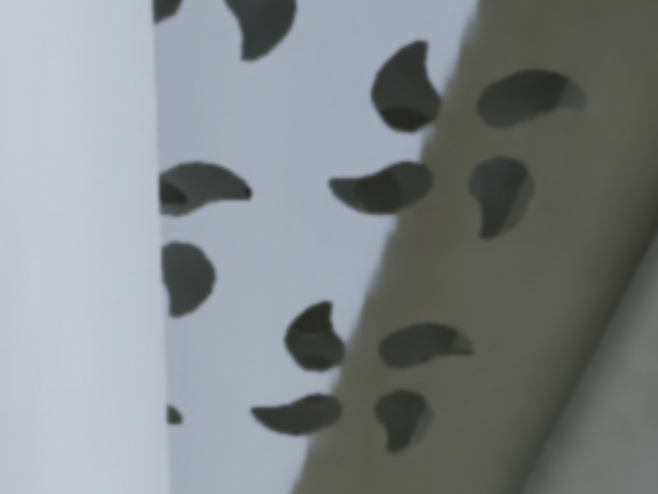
Which is at a greater distance from the camera, the spot at (514,191) or the spot at (572,8)?
[A] the spot at (572,8) [B] the spot at (514,191)
[B] the spot at (514,191)
Let me know the depth of the spot at (116,6).
[A] 13.1 cm [B] 26.7 cm [C] 6.5 cm
[C] 6.5 cm
distance from camera to the spot at (141,87)?
[A] 13.2 cm [B] 6.9 cm
[B] 6.9 cm
